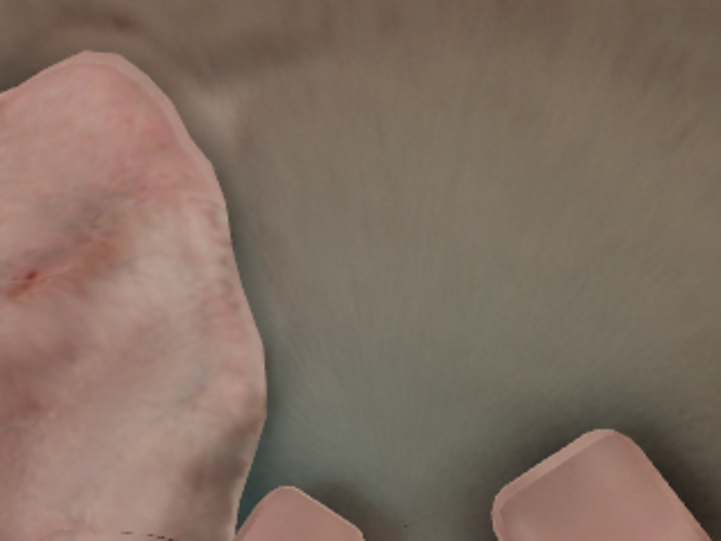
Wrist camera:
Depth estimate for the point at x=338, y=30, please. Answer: It's about 0.156 metres away.
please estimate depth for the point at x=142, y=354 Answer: The camera is 0.137 metres from the point at x=142, y=354.
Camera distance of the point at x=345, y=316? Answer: Looks like 0.148 metres.
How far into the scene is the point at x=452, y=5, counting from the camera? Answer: It's roughly 0.156 metres from the lens.
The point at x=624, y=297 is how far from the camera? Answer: Looks like 0.147 metres.
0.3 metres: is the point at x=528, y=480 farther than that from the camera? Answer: no
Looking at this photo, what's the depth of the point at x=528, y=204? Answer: Its depth is about 0.150 metres.
